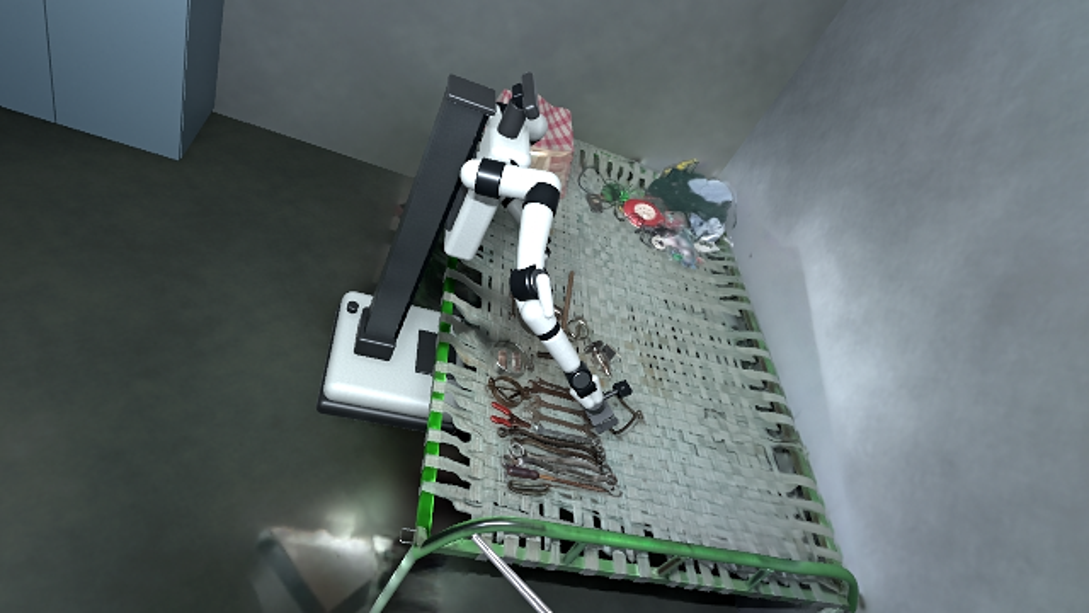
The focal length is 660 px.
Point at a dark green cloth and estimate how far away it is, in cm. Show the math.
Pixel: (674, 188)
Endpoints: (668, 167), (723, 222)
Span in the image = √((723 - 668)² + (222 - 167)²) = 78 px
Physical span ≈ 38.4 cm
Depth = focal length · physical span / span in the image = 660 · 38.4 / 78 = 324.9 cm
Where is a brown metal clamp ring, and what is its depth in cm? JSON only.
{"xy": [494, 390], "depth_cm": 196.7}
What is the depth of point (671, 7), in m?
2.812
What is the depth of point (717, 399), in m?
2.371
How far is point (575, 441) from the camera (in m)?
1.984
